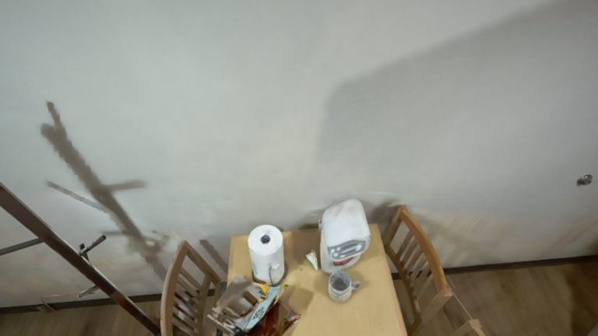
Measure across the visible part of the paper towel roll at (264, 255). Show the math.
True size: about 13.7 cm
Opposite edges: (250, 258), (283, 253)
Apparent size = sqrt((283 - 250)^2 + (258 - 253)^2) = 33 px
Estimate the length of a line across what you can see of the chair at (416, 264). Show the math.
True size: about 51.9 cm
Opposite edges: (400, 206), (431, 318)
Apparent size = sqrt((431 - 400)^2 + (318 - 206)^2) = 116 px
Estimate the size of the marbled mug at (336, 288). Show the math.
True size: about 12.0 cm
Opposite edges: (330, 296), (349, 276)
Apparent size = sqrt((349 - 330)^2 + (296 - 276)^2) = 28 px
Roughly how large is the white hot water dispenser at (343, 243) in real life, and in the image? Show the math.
True size: about 29.7 cm
Opposite edges: (333, 206), (350, 266)
Apparent size = sqrt((350 - 333)^2 + (266 - 206)^2) = 62 px
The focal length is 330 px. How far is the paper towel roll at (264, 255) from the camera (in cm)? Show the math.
Distance from the camera = focal length * true size / apparent size = 330 * 13.7 / 33 = 137.0 cm
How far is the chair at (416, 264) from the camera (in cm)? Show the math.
Distance from the camera = focal length * true size / apparent size = 330 * 51.9 / 116 = 147.6 cm
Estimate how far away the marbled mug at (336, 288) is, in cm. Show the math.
Distance from the camera = focal length * true size / apparent size = 330 * 12.0 / 28 = 141.4 cm
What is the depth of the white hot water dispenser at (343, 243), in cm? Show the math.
Distance from the camera = focal length * true size / apparent size = 330 * 29.7 / 62 = 158.1 cm
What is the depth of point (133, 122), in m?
1.205
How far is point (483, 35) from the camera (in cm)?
104.8
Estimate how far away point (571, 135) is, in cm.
139.7
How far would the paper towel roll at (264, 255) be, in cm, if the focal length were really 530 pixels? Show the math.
Distance from the camera = focal length * true size / apparent size = 530 * 13.7 / 33 = 220.0 cm
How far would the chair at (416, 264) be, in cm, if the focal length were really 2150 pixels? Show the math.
Distance from the camera = focal length * true size / apparent size = 2150 * 51.9 / 116 = 961.9 cm
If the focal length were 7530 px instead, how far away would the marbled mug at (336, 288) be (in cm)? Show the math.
Distance from the camera = focal length * true size / apparent size = 7530 * 12.0 / 28 = 3227.1 cm
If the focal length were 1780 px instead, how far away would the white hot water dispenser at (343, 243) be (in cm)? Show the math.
Distance from the camera = focal length * true size / apparent size = 1780 * 29.7 / 62 = 852.7 cm
